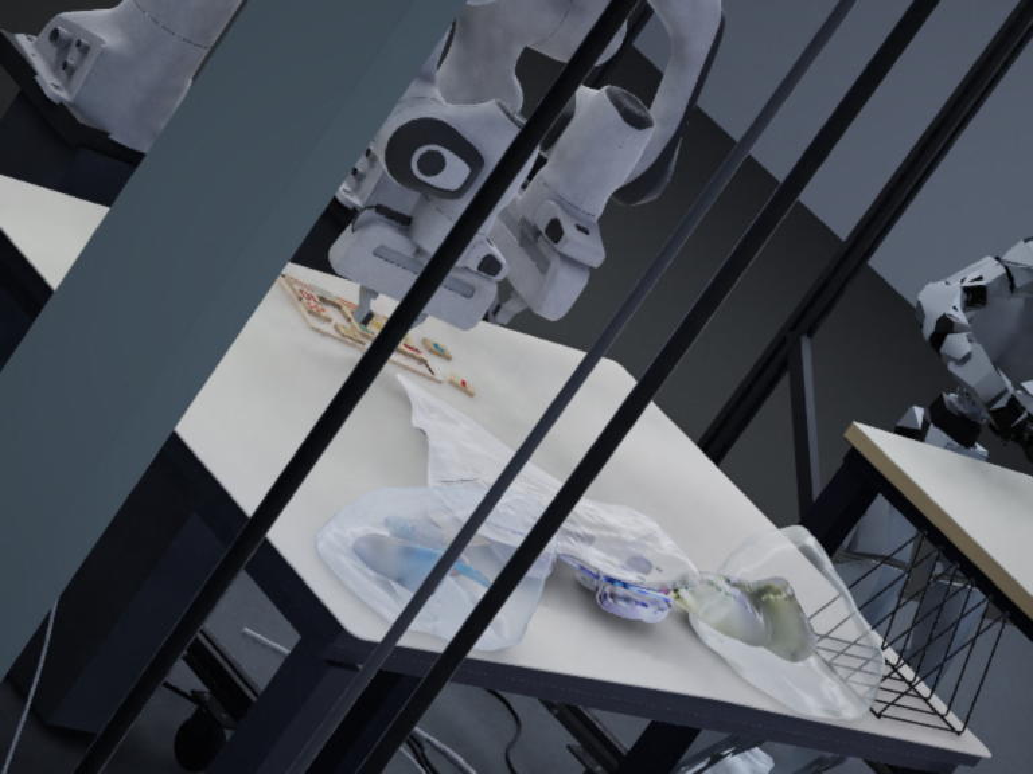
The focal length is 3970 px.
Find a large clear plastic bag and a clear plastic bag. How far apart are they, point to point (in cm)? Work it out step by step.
Large clear plastic bag: pixel (618, 566), depth ≈ 422.4 cm
Clear plastic bag: pixel (819, 641), depth ≈ 436.1 cm
Gap across the image ≈ 24.2 cm
Depth gap = 436.1 - 422.4 = 13.7 cm
Distance = √(gap across the image² + depth gap²) = √(24.2² + 13.7²) = 27.8 cm
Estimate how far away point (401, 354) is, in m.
4.592
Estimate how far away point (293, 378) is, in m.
4.288
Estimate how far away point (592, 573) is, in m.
4.192
